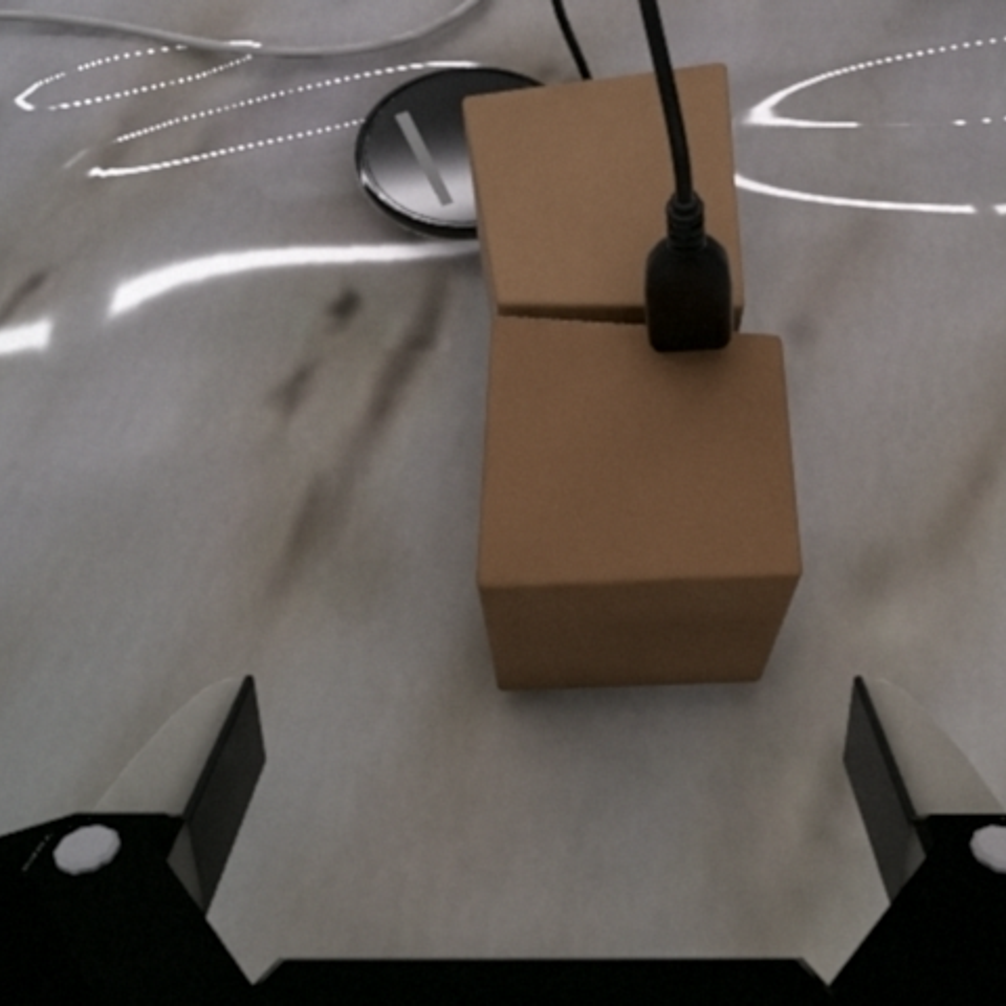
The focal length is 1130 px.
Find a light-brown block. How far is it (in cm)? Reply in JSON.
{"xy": [663, 573], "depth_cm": 19.2}
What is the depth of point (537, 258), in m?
0.23
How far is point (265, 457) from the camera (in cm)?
26.8
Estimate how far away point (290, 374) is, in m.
0.28
